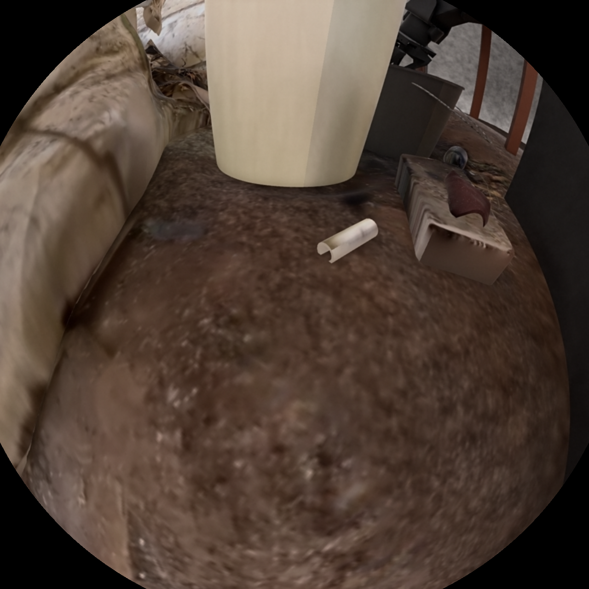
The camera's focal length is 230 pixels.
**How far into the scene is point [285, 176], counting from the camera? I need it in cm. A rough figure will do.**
24 cm

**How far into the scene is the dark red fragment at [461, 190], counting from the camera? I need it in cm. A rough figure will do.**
15 cm

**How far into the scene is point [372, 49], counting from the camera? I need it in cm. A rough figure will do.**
12 cm

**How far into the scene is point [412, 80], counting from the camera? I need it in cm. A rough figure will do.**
20 cm

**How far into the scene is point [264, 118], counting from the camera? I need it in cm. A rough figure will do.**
18 cm

